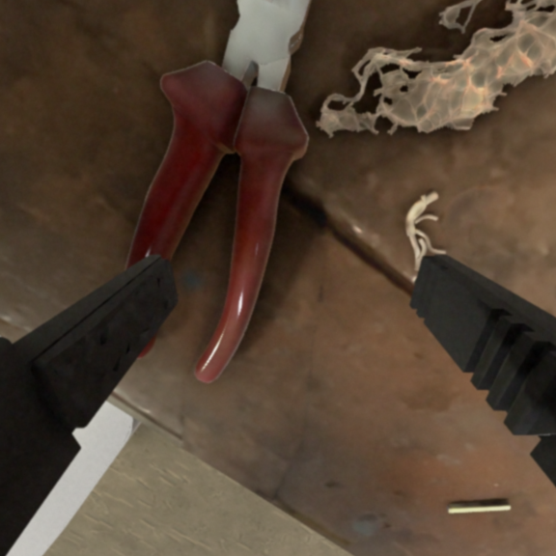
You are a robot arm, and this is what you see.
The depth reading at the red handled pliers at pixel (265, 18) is 7.1 cm.
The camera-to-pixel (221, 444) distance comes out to 14.3 cm.
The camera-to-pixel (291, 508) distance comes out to 15.4 cm.
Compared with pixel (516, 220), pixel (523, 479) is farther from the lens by 3.7 cm.
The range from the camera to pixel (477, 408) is 12.9 cm.
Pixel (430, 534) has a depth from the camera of 15.4 cm.
